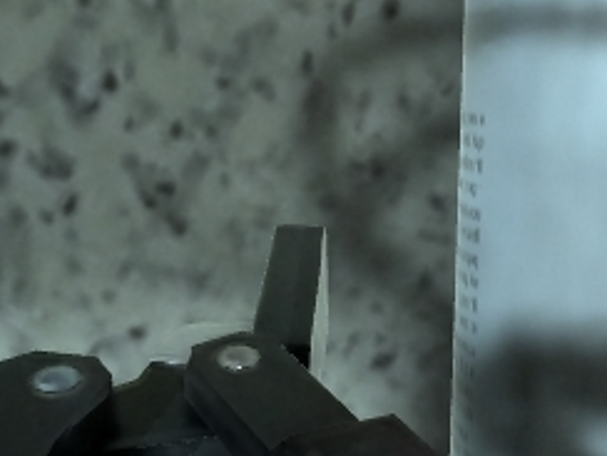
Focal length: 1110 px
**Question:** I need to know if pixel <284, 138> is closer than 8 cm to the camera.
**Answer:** No

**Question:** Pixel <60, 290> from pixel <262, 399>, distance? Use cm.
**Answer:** 7.8 cm

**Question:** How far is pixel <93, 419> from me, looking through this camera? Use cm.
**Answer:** 11.0 cm

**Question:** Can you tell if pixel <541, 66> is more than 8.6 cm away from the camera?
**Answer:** Yes

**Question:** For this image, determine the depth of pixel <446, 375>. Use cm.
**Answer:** 17.7 cm

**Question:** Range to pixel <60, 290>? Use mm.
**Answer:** 180 mm

